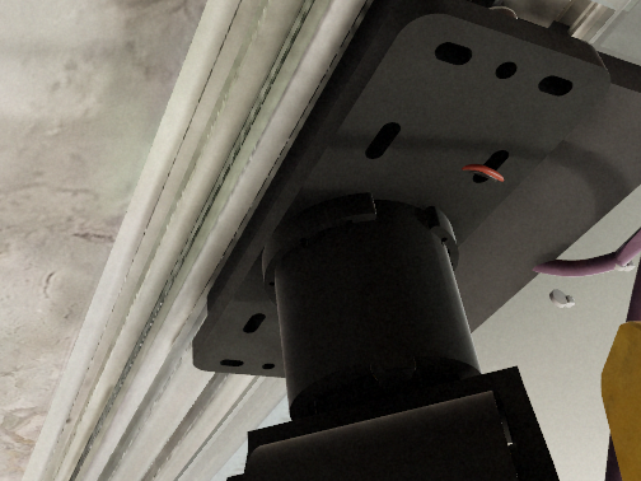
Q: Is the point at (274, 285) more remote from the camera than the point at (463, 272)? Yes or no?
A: No
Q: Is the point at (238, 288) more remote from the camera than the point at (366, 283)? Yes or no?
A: Yes
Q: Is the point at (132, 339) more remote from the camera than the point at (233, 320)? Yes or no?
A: Yes
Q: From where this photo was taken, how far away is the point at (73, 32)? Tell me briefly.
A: Relative to the camera, the point at (73, 32) sits at a depth of 200 mm.
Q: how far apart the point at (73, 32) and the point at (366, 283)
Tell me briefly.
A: Taking depth into account, the point at (73, 32) and the point at (366, 283) are 112 mm apart.
